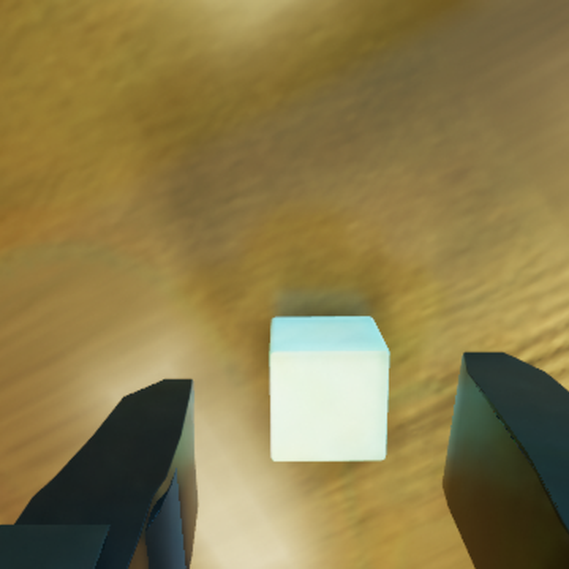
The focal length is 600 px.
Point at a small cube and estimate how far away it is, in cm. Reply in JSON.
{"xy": [331, 376], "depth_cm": 11.4}
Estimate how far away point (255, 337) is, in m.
0.137
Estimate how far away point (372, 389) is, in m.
0.115
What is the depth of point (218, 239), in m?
0.132
